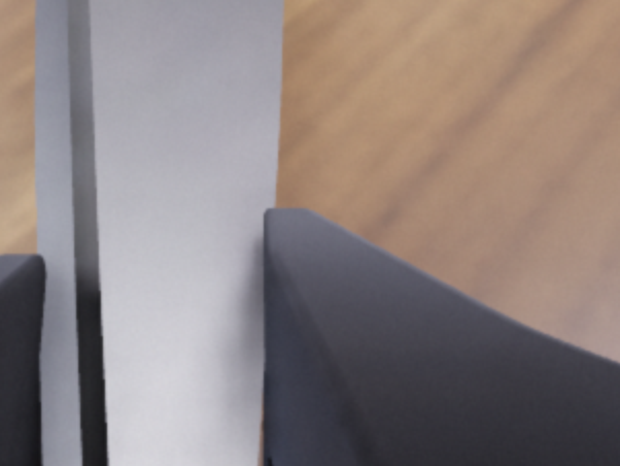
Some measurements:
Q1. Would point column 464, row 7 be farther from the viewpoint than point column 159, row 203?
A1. Yes

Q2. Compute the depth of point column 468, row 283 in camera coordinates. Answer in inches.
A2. Approx. 5.5 in

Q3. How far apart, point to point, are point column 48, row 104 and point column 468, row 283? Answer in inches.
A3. Approx. 3.1 in

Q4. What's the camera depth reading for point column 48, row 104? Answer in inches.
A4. Approx. 2.9 in

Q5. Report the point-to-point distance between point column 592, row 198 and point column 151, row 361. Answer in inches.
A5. Approx. 3.6 in

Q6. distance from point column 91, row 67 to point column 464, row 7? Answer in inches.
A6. Approx. 3.6 in

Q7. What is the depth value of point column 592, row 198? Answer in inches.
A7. Approx. 5.7 in

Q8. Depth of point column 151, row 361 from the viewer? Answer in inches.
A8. Approx. 2.6 in

